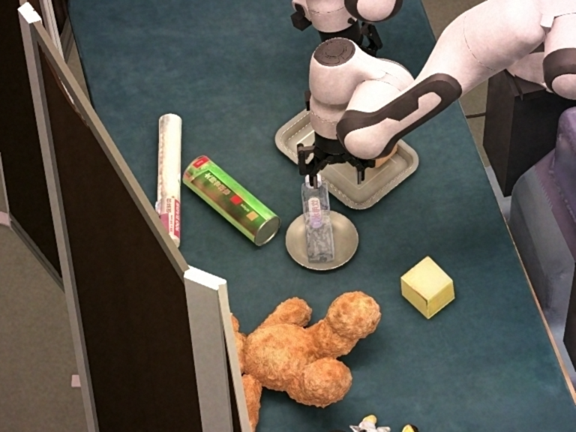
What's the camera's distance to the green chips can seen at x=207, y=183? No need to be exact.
3.9 meters

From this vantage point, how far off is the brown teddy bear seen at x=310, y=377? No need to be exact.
3.6 meters

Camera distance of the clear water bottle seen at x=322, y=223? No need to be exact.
3.8 meters

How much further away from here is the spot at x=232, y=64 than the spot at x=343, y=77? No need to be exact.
0.6 meters

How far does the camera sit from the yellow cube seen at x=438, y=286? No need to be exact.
3.7 meters

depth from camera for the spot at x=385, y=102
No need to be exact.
3.5 meters

